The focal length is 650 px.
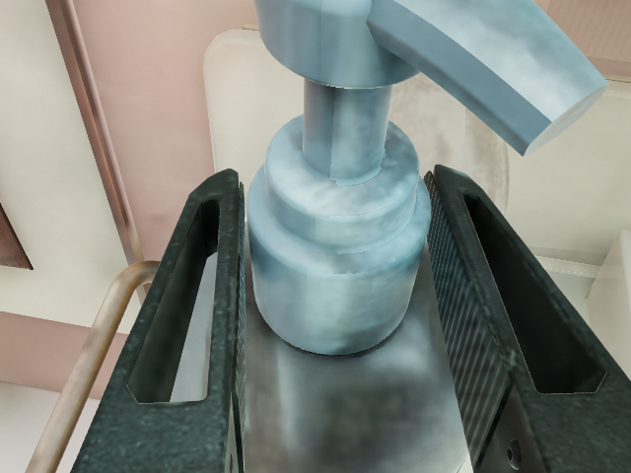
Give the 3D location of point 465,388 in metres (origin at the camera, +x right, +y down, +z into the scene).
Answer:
(0.021, 0.022, 0.093)

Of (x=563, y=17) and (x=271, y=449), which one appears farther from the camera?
(x=563, y=17)

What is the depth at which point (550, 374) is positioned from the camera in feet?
0.300

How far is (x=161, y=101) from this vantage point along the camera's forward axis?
37.7 cm

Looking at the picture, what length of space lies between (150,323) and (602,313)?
32.6 centimetres

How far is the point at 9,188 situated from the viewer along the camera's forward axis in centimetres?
45.2

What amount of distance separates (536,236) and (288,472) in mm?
305

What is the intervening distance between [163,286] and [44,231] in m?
0.435

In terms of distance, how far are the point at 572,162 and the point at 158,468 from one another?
12.50 inches

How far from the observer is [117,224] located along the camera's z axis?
457mm

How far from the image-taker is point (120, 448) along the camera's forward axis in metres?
0.067

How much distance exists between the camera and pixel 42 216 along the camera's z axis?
18.51 inches

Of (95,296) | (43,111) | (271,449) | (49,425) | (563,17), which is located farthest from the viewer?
(95,296)

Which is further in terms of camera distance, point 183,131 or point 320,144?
point 183,131

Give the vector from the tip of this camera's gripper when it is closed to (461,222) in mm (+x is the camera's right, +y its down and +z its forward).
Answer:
(19, 5, -16)

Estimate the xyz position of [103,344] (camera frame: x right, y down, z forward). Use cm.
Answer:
(-12.7, 6.4, 38.9)

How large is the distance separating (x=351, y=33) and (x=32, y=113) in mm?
372

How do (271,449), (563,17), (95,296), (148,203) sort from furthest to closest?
(95,296), (148,203), (563,17), (271,449)

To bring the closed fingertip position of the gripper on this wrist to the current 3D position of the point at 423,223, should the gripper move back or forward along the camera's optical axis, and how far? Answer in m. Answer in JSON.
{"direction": "back", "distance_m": 0.018}

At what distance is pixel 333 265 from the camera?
9.5 cm

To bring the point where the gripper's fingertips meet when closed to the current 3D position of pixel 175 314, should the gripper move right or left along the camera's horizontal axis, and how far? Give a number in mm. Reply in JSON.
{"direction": "left", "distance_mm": 24}

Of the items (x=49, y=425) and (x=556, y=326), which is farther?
(x=49, y=425)

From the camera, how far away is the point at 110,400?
0.236 feet

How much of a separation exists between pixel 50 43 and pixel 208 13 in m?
0.090

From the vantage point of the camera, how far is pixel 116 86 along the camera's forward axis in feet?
1.225

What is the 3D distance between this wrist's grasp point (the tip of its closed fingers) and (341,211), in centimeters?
2.9

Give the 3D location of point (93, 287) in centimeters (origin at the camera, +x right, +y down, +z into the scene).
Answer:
(-18.3, 4.2, 53.6)
